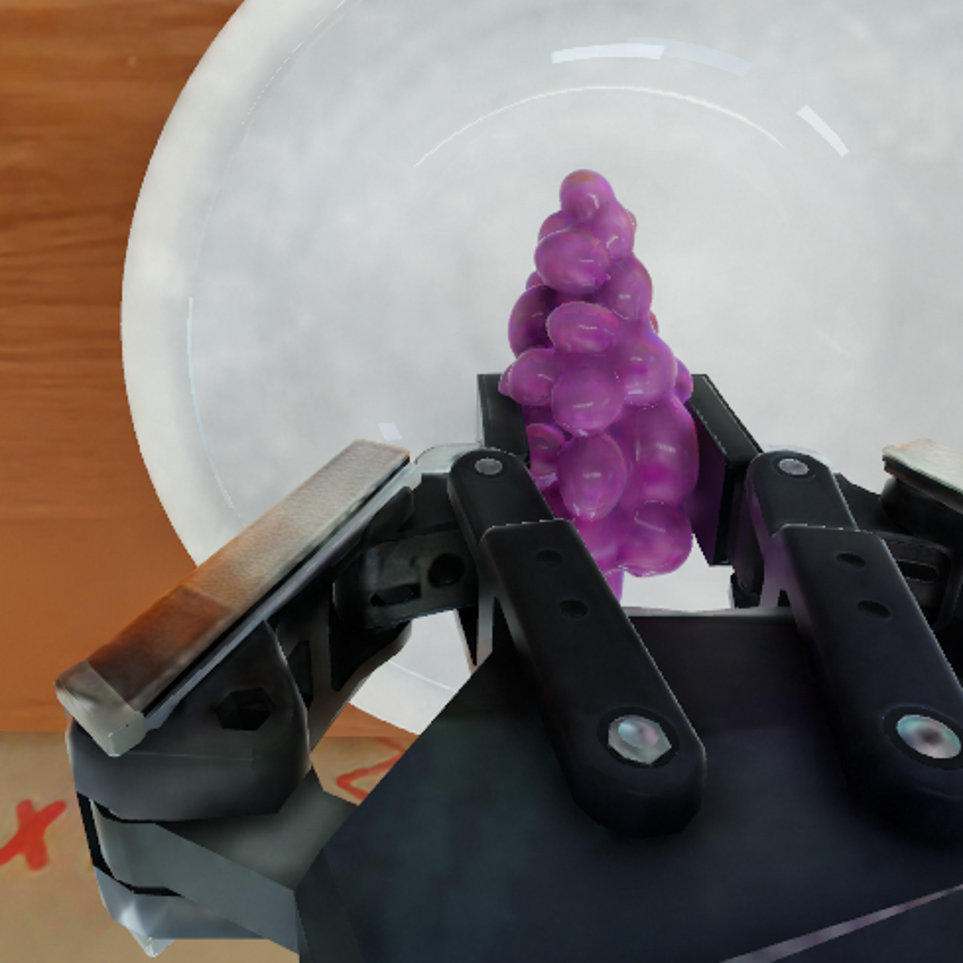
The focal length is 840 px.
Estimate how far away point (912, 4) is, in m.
0.151
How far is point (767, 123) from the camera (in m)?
0.203
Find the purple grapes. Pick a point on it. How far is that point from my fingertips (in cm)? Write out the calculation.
Where the fingertips would meet: pixel (587, 413), depth ≈ 17.2 cm
Purple grapes: pixel (583, 276), depth ≈ 14.2 cm
Ahead = object depth - fingertip depth = 14.2 - 17.2 = -3.0 cm
Right of the fingertips ≈ -0.6 cm
Down from the fingertips ≈ -2.4 cm
Straight-line distance = √(ahead² + right² + down²) = √((-3.0)² + (-0.6)² + (-2.4)²) = 3.9 cm
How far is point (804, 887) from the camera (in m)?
0.067
